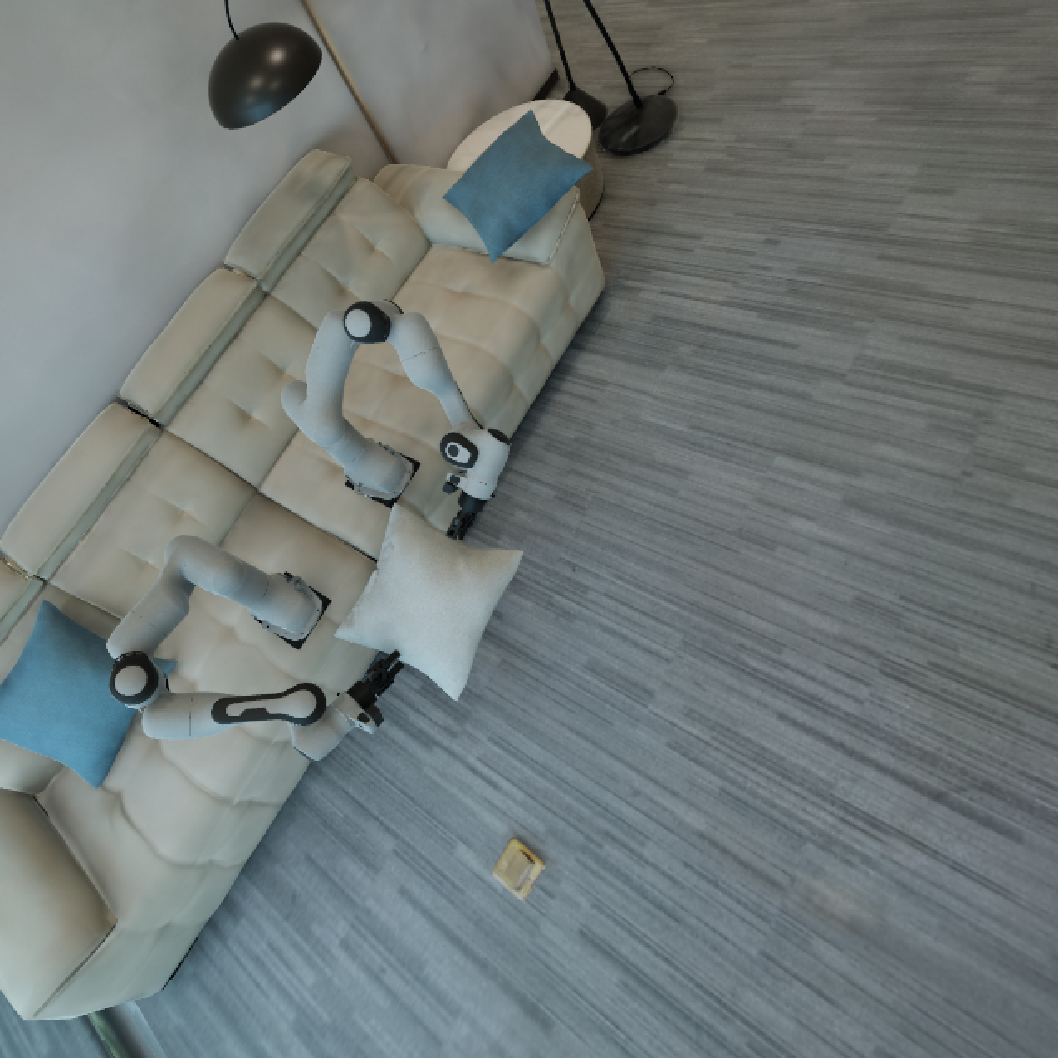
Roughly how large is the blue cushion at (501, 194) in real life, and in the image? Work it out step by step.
Actual size ≈ 37.2 cm
Edge pixels: (471, 224), (553, 144)
Size in the image = sqrt((553 - 471)^2 + (224 - 144)^2) = 115 px
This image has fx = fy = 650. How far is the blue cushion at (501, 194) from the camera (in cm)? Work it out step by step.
Depth = focal length * actual size / size in the image = 650 * 37.2 / 115 = 210.3 cm
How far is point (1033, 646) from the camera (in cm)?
163.1
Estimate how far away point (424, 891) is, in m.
1.900
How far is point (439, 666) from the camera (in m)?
1.722
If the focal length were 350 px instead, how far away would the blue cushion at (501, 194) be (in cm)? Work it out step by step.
Depth = focal length * actual size / size in the image = 350 * 37.2 / 115 = 113.2 cm
